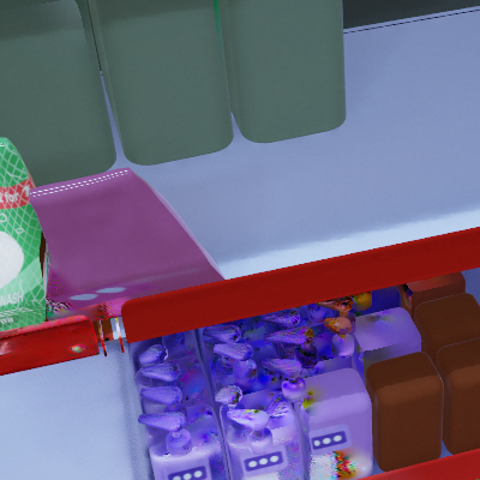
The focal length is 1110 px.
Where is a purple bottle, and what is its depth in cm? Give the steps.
Pixel: (169, 437)
Edge pixels: (146, 440), (219, 428)
Span in the image = sqrt((219 - 146)^2 + (440 - 428)^2) = 74 px
Physical span: about 7.7 cm
Depth = focal length * physical span / span in the image = 1110 * 7.7 / 74 = 115.5 cm
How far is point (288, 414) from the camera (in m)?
1.169
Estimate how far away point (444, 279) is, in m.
1.325
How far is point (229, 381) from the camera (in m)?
1.209
